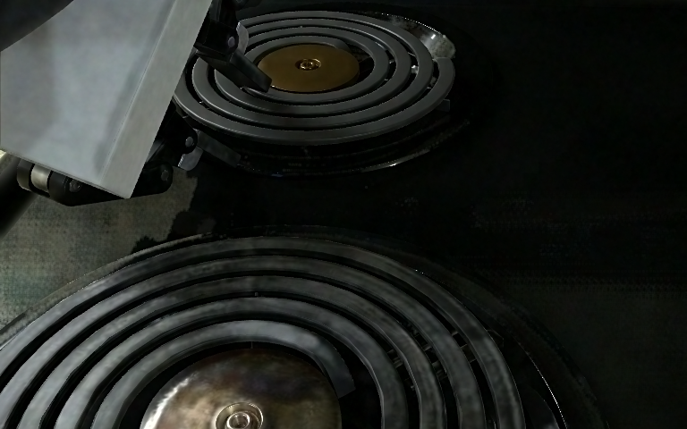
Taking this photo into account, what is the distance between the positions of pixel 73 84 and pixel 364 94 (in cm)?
22.6

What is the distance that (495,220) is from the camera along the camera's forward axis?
0.336 m

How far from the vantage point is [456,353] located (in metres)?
0.255

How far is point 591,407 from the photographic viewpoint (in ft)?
0.826

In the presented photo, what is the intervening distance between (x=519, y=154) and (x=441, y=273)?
0.324 feet

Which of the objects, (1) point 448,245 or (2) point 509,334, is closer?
(2) point 509,334

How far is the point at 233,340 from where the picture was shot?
267 mm

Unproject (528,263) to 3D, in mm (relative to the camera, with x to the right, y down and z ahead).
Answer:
(75, 20, 313)

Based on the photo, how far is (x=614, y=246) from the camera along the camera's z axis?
1.044 ft

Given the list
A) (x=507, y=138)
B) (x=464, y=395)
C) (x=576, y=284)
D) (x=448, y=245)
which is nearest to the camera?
(x=464, y=395)

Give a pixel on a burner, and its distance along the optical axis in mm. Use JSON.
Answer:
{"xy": [335, 111], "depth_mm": 375}

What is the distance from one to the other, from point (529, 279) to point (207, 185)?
157mm

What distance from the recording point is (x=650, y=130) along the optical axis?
1.264 ft

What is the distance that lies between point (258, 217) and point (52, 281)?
0.090 metres

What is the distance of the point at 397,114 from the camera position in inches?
14.61

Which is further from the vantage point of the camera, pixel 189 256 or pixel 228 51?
pixel 228 51

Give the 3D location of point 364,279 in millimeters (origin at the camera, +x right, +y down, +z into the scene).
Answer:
(8, 24, 286)

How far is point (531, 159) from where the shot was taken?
37.1 cm
